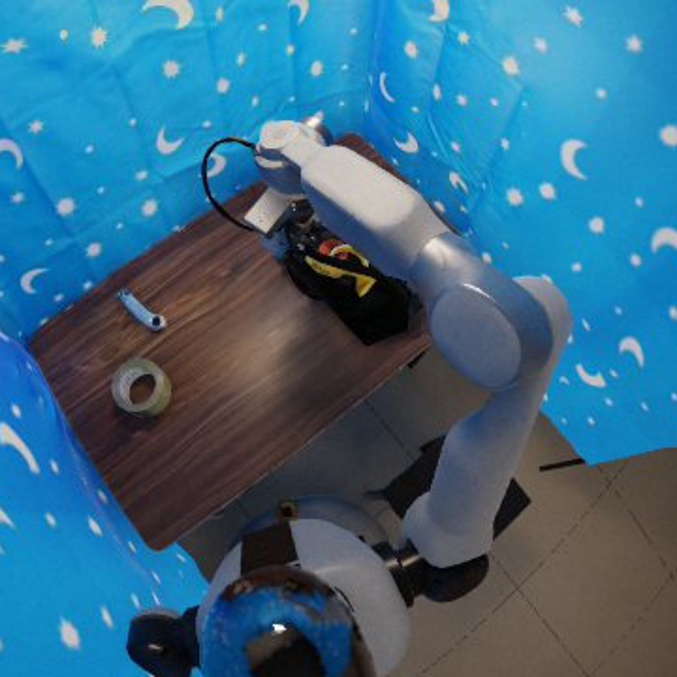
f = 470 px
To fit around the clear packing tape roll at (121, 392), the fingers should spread 12.9cm.
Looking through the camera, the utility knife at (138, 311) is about 102.4cm away.
